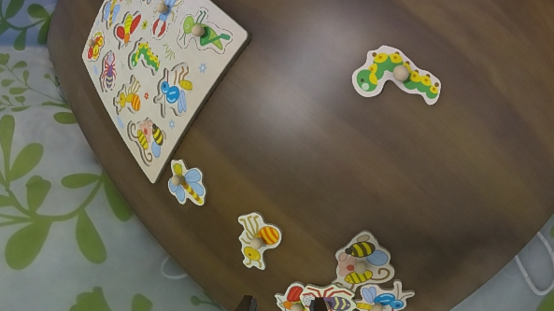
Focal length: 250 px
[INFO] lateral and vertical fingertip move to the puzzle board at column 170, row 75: left by 5.4 inches, then up by 7.0 inches
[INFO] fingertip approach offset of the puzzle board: 4.7 inches
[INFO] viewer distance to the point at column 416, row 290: 8.1 inches
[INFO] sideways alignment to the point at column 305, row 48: right by 0.5 inches
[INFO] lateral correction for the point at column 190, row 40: left
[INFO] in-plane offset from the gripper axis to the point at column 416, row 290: right by 5.0 inches, then down by 2.1 inches
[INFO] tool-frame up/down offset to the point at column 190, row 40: up by 8.1 inches
